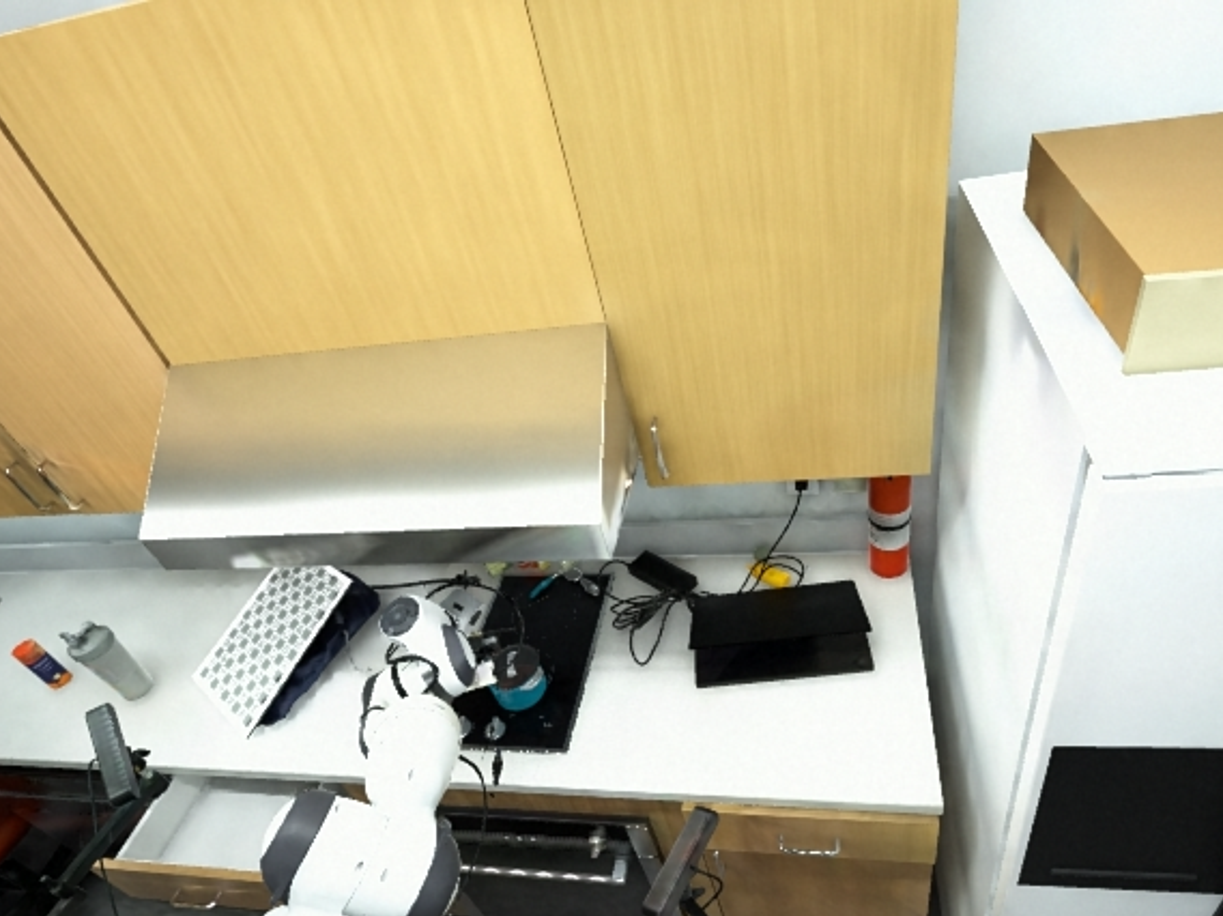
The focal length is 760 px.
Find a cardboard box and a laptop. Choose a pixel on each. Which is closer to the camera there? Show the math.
Cardboard box: at (1187, 201), depth ≈ 76.0 cm
Laptop: at (774, 622), depth ≈ 153.3 cm
Comparison: 76.0 < 153.3
Closer to the camera: cardboard box
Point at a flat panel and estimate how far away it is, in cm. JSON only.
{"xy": [297, 603], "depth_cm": 185.1}
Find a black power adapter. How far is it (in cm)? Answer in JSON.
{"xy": [680, 581], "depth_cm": 174.5}
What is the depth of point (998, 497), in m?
1.023
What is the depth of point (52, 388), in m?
1.320
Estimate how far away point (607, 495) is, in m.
1.042
